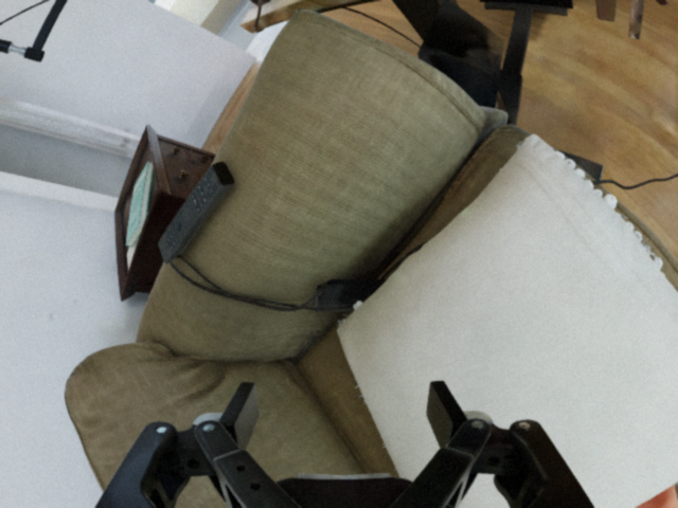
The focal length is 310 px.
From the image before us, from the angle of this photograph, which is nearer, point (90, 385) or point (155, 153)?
point (90, 385)

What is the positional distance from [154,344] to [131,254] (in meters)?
0.515

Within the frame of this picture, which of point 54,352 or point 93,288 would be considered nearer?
point 54,352

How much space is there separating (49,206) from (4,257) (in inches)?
13.93

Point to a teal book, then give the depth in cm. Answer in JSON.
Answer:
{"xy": [137, 220], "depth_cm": 76.9}

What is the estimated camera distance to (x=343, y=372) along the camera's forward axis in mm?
561

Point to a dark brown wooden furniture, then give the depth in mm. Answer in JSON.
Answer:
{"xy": [177, 163], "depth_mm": 916}

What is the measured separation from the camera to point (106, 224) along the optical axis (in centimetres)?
105.4

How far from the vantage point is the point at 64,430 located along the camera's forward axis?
44.9cm

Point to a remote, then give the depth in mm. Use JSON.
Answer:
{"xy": [211, 183], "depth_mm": 386}

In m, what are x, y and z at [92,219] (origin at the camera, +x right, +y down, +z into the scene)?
(-1.018, -0.142, 1.013)

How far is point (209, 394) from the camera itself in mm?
462

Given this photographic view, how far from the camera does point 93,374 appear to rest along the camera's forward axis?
0.410m

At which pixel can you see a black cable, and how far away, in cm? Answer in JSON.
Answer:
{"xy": [317, 293], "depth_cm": 43.4}

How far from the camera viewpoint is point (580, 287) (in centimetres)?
23.0

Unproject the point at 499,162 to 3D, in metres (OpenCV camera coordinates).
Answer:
(0.233, -0.133, 0.402)

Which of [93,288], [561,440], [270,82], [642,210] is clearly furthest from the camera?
[93,288]

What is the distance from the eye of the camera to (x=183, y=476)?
0.300 ft

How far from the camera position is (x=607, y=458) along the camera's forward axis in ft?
0.550

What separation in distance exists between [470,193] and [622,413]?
353mm

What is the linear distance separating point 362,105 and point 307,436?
1.663 feet
